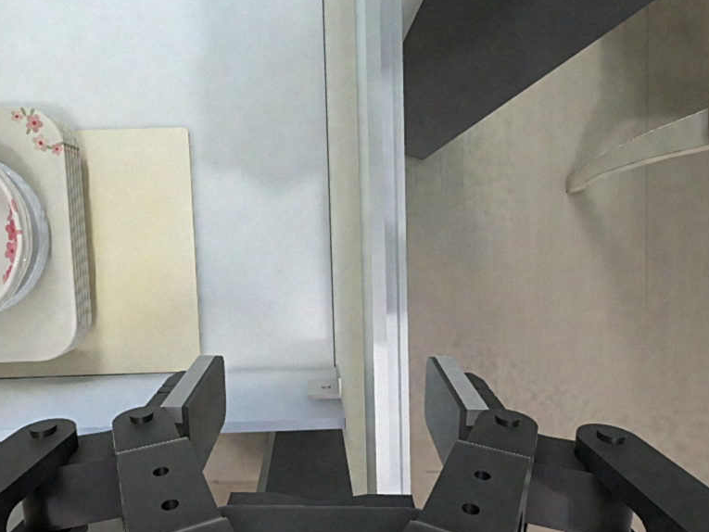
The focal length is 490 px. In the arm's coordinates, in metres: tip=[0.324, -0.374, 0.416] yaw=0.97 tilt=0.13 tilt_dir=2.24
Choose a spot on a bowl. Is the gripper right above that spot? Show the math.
Bowl: at (25, 257)
Going straight down, the gripper lands at: (314, 280)
Error right in the image ~ -0.246 m
Error up in the image ~ 0.030 m
Image right, in the arm's axes = (cos(yaw), sin(yaw)) = (cos(0.97), sin(0.97)) = (0.565, 0.825)
Image up, in the arm's axes = (-sin(yaw), cos(yaw)) = (-0.825, 0.565)
Move = error right * image right + error up * image up = -0.246 * (0.565, 0.825) + 0.030 * (-0.825, 0.565) = (-0.164, -0.186) m
Target = tip + move = (0.324, -0.374) + (-0.164, -0.186) = (0.160, -0.560) m
Distance to move = sqrt((-0.164)**2 + (-0.186)**2) = 0.248 m
Lined up (within 0.02 m)? 0.248 >= 0.02, so no
